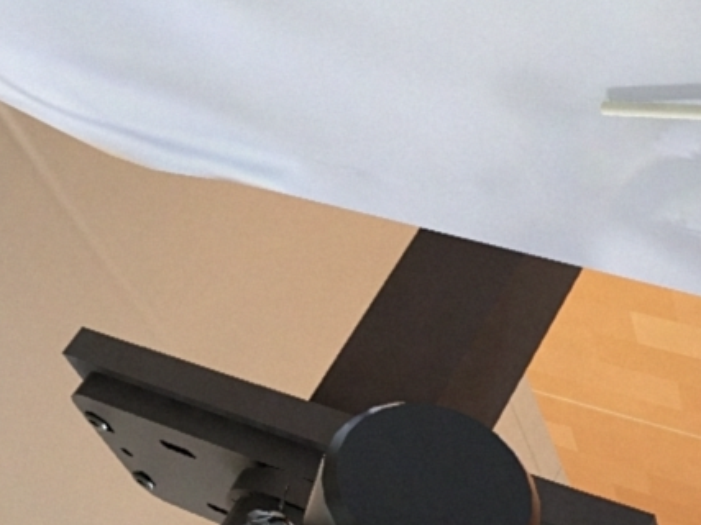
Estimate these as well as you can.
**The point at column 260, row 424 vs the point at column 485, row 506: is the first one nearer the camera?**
Nope.

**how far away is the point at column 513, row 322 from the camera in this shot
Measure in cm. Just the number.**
43.9

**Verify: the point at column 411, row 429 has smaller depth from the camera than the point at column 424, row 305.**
Yep.

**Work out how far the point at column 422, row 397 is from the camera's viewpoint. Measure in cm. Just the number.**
40.9

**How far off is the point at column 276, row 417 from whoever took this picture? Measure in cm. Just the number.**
39.7

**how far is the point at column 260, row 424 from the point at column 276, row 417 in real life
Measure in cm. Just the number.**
0.6

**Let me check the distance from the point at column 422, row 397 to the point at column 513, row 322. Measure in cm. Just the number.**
4.9

